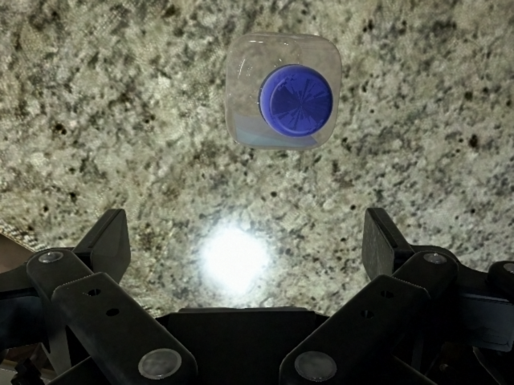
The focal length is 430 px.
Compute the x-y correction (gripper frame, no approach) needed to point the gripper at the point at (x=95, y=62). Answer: Left: 0.124 m, up: 0.052 m.
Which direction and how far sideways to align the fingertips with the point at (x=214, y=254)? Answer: Left: 0.036 m.
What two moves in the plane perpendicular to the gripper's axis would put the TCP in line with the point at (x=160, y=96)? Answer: Left: 0.075 m, up: 0.025 m.
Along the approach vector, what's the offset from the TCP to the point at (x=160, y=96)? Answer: 0.198 m.
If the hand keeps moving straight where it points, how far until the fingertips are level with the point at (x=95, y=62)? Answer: 0.194 m.
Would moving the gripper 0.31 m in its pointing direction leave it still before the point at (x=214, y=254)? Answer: No.
